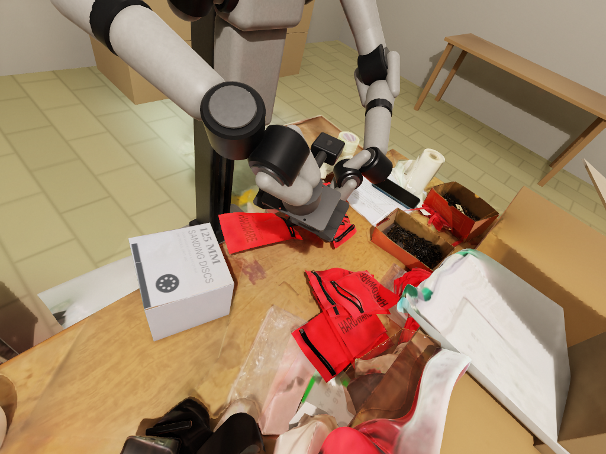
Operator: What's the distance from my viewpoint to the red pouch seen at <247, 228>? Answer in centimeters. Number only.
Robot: 75.5
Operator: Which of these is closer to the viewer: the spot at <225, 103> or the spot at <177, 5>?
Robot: spot at <225, 103>
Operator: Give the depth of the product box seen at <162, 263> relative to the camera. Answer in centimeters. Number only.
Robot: 56.1
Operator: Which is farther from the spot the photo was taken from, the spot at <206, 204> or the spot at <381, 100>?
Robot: spot at <206, 204>
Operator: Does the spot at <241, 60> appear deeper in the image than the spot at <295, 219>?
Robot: Yes
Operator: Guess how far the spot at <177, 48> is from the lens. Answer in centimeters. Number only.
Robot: 30.8
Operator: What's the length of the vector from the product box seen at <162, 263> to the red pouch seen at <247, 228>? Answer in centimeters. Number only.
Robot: 23.6
